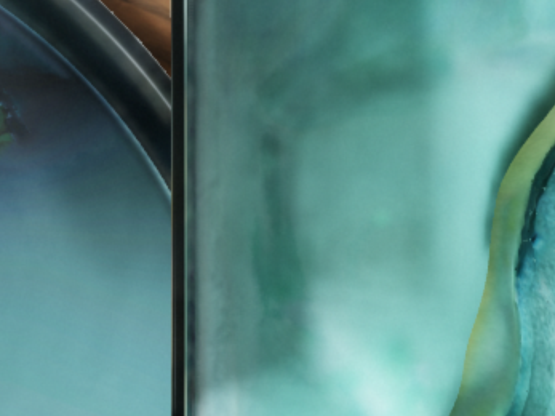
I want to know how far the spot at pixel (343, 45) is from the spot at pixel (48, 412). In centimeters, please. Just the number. 13.3
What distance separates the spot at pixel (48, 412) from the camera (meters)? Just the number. 0.168
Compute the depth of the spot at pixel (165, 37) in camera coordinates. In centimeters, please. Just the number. 17.8
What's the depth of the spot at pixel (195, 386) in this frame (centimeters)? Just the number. 10.8
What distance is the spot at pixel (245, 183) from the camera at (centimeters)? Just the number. 10.9
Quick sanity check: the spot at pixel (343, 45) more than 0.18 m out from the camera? No
